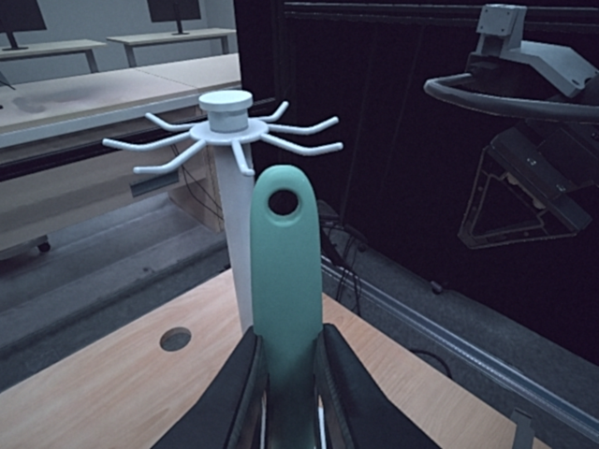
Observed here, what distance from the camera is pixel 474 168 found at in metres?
1.244

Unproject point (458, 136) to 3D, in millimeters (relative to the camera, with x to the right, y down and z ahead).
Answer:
(555, -309, 1271)

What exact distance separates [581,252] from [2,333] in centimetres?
204.1

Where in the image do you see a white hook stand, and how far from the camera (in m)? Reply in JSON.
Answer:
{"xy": [234, 123], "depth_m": 0.171}

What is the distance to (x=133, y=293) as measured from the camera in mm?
1545

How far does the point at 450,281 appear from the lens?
57.05 inches

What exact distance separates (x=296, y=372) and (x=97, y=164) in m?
1.504

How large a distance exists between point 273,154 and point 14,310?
1254mm

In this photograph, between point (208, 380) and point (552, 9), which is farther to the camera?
point (552, 9)

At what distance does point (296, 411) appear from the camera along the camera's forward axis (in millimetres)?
95

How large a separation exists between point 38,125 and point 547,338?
1893mm

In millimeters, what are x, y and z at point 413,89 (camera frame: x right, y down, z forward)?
(419, -498, 1339)

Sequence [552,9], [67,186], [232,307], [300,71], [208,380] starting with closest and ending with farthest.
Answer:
[208,380] < [232,307] < [552,9] < [67,186] < [300,71]

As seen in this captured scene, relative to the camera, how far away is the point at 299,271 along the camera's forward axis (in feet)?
0.270

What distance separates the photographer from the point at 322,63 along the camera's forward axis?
1627 millimetres

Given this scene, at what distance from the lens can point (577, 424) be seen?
1.035 m

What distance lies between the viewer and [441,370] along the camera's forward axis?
1.211 metres

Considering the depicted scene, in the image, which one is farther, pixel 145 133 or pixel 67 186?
pixel 67 186
